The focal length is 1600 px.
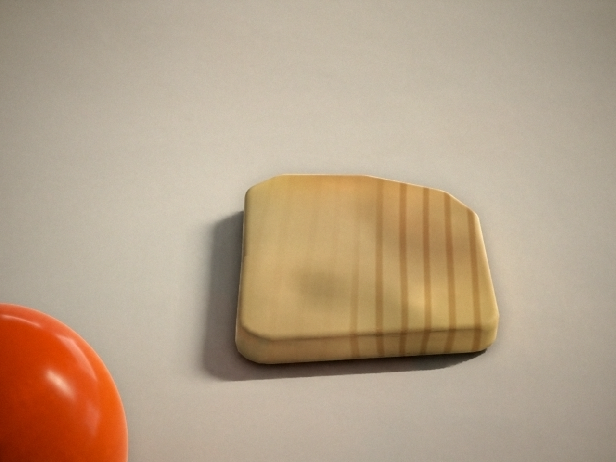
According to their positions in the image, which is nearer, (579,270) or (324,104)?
(579,270)

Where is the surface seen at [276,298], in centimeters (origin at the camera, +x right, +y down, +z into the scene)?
(-0.7, 1.5, 36.9)

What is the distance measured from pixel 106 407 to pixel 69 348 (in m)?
0.012

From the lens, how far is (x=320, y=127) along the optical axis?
45.5cm

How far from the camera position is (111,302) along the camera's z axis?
37.8 cm

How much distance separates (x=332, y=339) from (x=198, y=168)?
9.1 cm

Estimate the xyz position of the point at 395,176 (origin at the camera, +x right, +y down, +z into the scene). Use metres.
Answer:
(0.024, -0.015, 0.435)

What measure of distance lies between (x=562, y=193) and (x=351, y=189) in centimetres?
6.2

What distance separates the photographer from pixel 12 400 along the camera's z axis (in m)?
0.274

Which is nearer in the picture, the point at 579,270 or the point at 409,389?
the point at 409,389

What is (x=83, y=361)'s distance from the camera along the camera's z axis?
28.8cm

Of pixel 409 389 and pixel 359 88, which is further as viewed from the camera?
pixel 359 88

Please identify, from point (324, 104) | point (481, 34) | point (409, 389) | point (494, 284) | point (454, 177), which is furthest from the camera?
point (481, 34)

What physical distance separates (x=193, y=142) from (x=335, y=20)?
9.2cm

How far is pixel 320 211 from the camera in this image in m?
0.401

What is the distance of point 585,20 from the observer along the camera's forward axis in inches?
20.72

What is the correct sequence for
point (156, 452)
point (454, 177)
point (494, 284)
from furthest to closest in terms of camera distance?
point (454, 177) > point (494, 284) > point (156, 452)

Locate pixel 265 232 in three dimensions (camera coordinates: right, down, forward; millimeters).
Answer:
(-10, 0, 391)

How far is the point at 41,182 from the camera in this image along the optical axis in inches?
16.56

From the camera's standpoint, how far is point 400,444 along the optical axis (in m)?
0.341

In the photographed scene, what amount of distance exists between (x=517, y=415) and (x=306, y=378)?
1.87 inches

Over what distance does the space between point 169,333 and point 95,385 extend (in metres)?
0.082

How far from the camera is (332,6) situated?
1.717 ft
